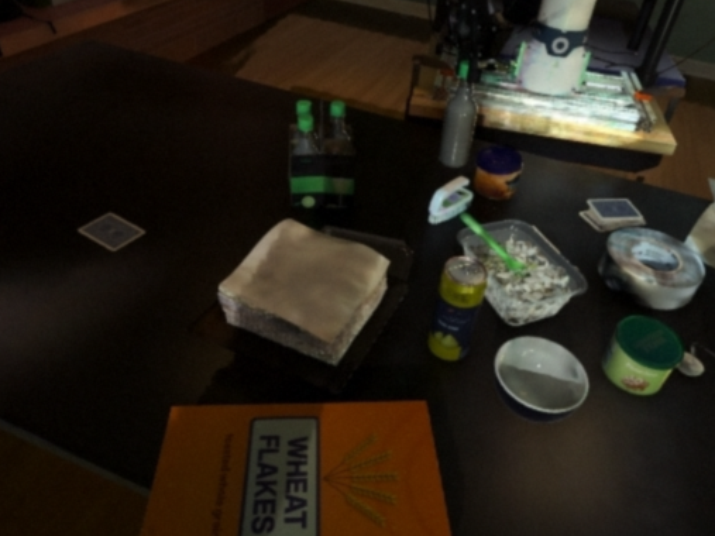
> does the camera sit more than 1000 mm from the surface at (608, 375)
Nope.
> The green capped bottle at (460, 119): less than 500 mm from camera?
Nope.
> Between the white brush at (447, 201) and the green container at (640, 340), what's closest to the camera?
green container
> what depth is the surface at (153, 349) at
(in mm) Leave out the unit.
754
